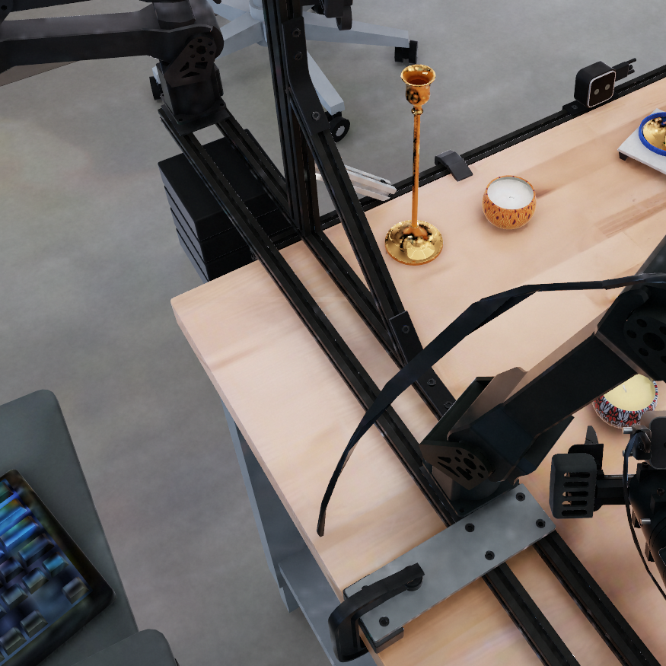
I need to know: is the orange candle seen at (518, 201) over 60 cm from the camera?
yes
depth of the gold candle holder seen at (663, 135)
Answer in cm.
around 105.9 cm
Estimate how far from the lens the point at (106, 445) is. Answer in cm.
around 184.5 cm
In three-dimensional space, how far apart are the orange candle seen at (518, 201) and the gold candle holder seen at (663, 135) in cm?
around 21.7 cm
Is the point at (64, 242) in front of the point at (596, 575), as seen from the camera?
no
